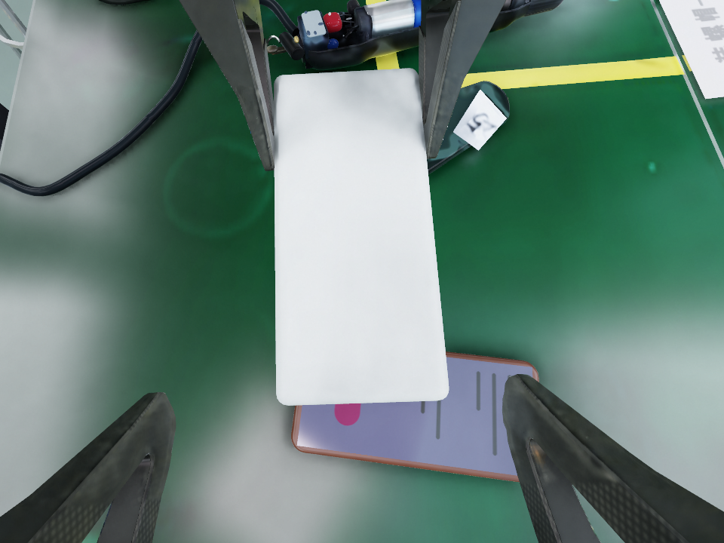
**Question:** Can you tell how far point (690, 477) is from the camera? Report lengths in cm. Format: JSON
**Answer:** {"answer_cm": 25.1}

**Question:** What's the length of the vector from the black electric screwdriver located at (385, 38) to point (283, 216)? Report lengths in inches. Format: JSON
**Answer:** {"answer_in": 9.0}

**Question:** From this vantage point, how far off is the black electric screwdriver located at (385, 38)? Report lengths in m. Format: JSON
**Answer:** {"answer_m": 0.302}

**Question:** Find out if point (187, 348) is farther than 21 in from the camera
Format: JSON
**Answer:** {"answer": false}

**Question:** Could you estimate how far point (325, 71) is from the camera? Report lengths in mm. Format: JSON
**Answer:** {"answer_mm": 328}

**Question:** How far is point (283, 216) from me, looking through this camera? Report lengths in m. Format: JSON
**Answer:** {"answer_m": 0.156}

